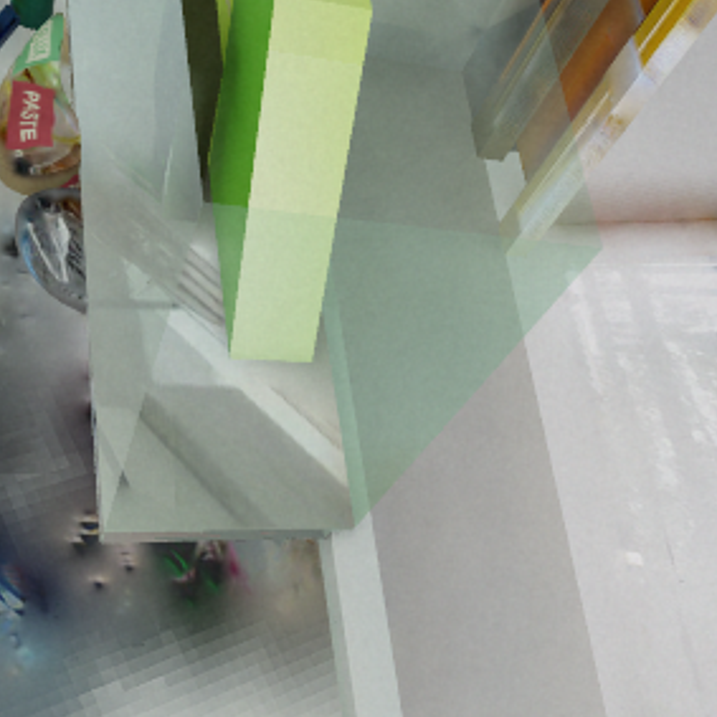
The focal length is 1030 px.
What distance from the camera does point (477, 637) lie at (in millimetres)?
1801

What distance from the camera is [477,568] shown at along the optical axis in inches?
73.68

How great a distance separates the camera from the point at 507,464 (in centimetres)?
200.9

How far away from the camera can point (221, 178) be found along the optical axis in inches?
32.52

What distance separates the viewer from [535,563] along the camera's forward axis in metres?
1.916

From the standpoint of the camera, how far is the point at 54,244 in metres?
0.802

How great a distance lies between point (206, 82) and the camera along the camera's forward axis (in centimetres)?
76.4

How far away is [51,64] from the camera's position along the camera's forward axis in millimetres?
859
